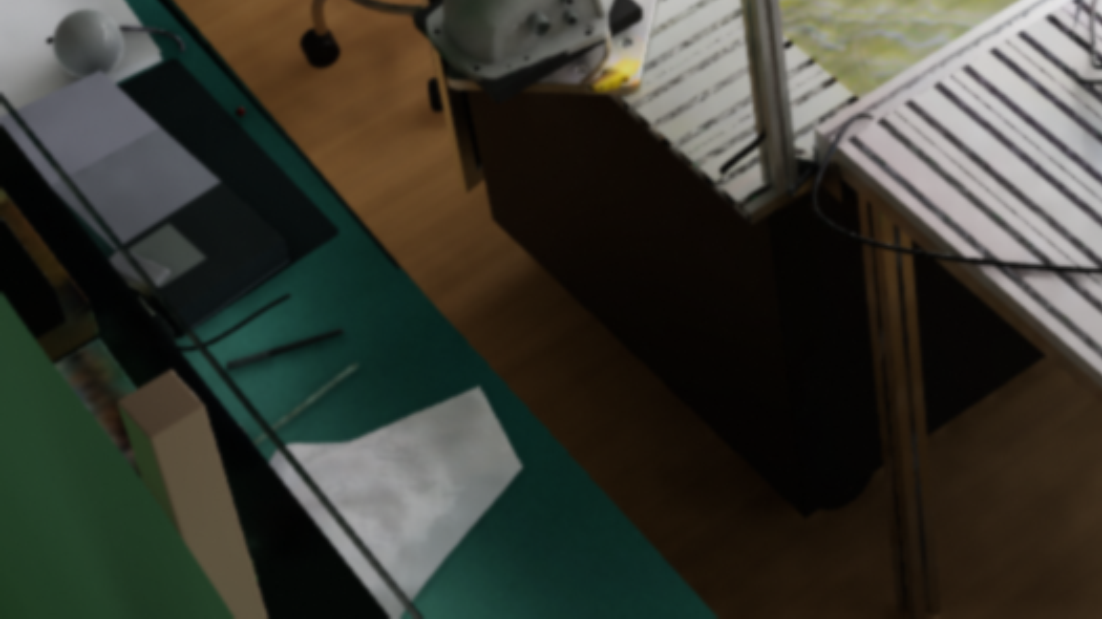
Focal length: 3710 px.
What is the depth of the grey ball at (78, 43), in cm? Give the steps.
Physical size: about 8.0 cm
Opposite edges: (53, 43), (123, 43)
Size in pixels = 123 - 53 = 70 px
Depth = focal length * physical size / size in pixels = 3710 * 8.0 / 70 = 424.0 cm
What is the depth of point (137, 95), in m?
4.269
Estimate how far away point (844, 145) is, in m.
4.019
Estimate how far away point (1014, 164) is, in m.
3.982
